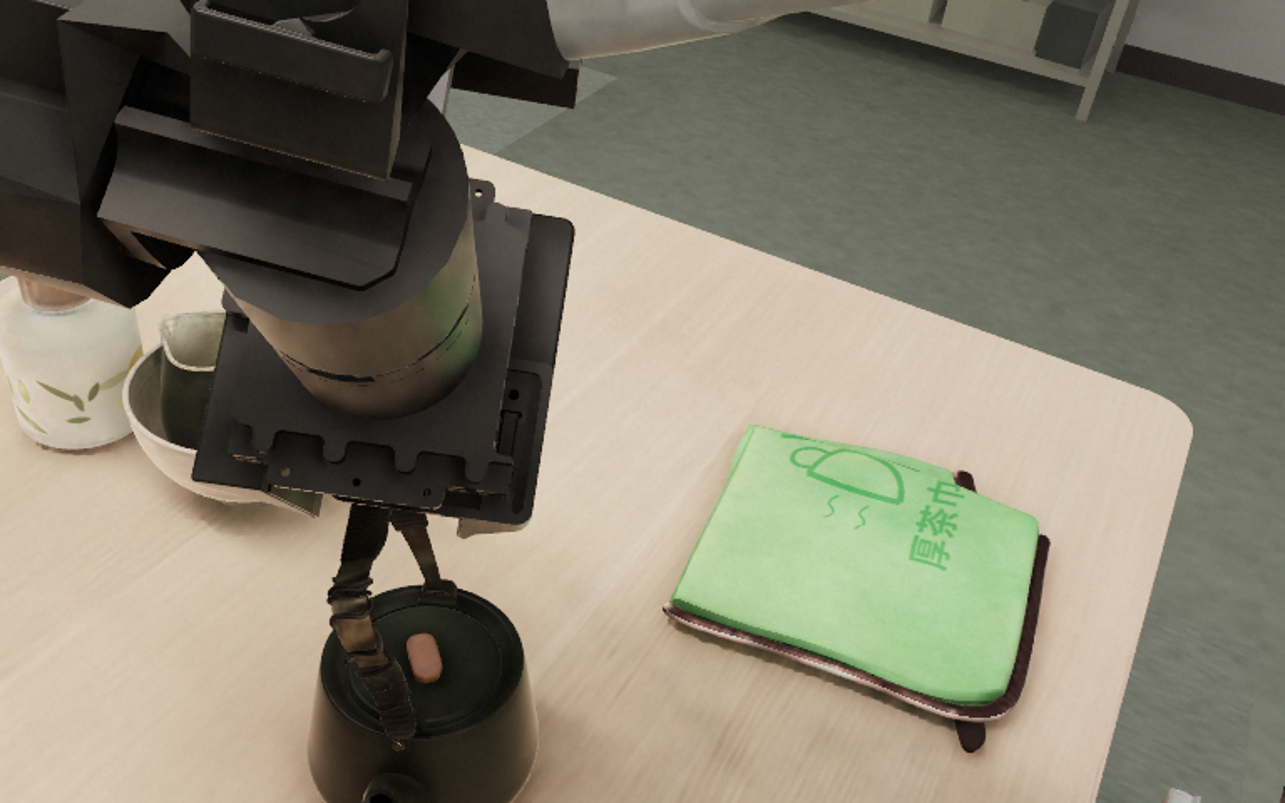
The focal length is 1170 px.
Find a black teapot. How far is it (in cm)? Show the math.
Position in the image: (470, 746)
Edge pixels: (321, 653), (524, 653)
Size in pixels = 524 − 321 = 203 px
Physical size ≈ 7.9 cm
Distance from the camera = focal length × physical size ÷ size in pixels = 1170 × 7.9 ÷ 203 = 45.5 cm
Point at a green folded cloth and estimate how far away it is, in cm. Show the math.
Position in the image: (954, 646)
Edge pixels: (718, 499), (1033, 642)
Size in pixels = √((1033 − 718)² + (642 − 499)²) = 346 px
Physical size ≈ 17.3 cm
Distance from the camera = focal length × physical size ÷ size in pixels = 1170 × 17.3 ÷ 346 = 58.5 cm
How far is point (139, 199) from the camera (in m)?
0.23
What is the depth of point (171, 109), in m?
0.23
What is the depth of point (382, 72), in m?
0.19
